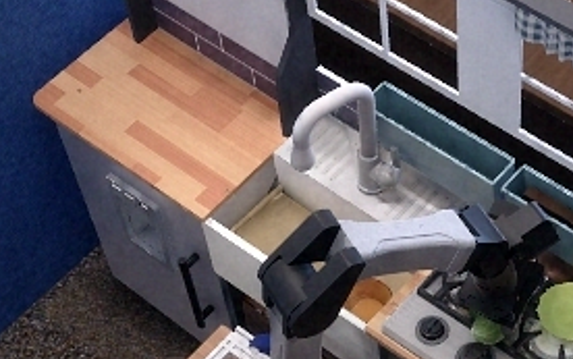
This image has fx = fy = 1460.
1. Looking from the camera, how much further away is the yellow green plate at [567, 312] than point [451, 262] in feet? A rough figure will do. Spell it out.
one foot
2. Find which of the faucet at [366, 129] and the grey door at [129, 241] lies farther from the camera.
the grey door
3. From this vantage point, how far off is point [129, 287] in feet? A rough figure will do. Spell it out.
nine feet
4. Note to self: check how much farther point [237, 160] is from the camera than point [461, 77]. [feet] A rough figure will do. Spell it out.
one foot
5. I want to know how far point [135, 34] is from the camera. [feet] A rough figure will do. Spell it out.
eight feet
